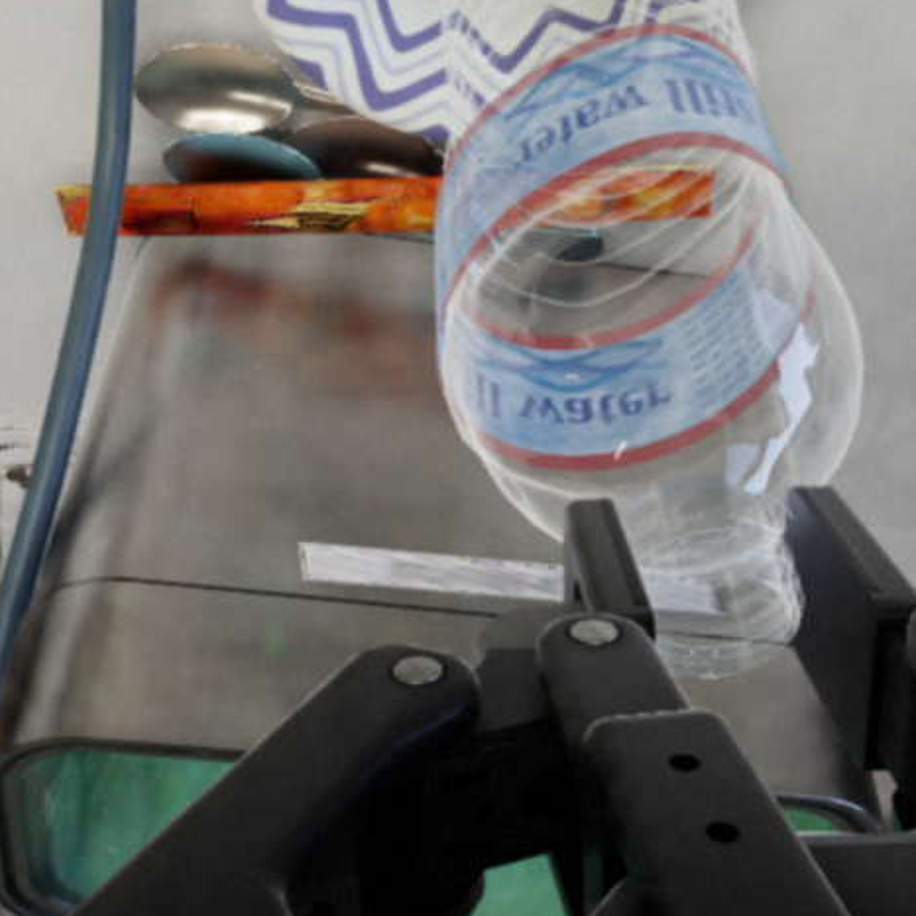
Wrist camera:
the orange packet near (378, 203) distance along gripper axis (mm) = 253
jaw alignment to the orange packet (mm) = left: 53; up: 9
